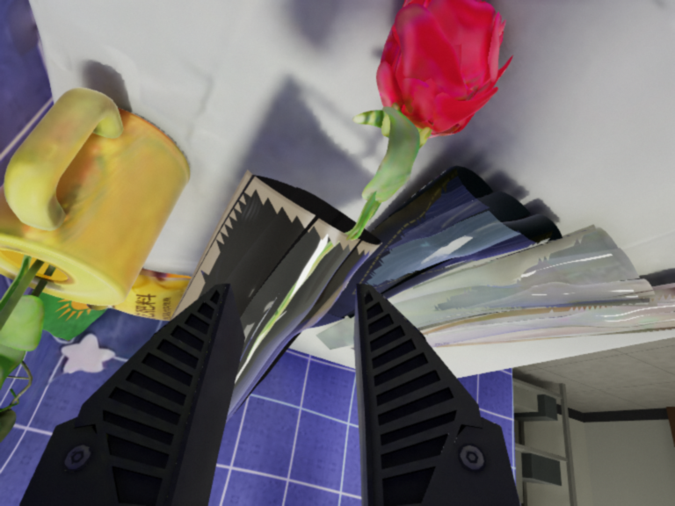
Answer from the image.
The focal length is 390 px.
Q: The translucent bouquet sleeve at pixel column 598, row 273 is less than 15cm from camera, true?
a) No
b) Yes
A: a) No
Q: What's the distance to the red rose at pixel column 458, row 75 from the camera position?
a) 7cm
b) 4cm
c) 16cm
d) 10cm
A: c) 16cm
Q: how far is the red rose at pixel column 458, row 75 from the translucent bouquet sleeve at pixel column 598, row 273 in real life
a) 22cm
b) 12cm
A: a) 22cm
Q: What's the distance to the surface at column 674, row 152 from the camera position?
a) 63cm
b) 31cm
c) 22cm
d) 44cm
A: c) 22cm
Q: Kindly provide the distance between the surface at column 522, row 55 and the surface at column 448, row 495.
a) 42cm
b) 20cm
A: b) 20cm
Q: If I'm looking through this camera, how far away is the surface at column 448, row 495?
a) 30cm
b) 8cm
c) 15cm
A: b) 8cm
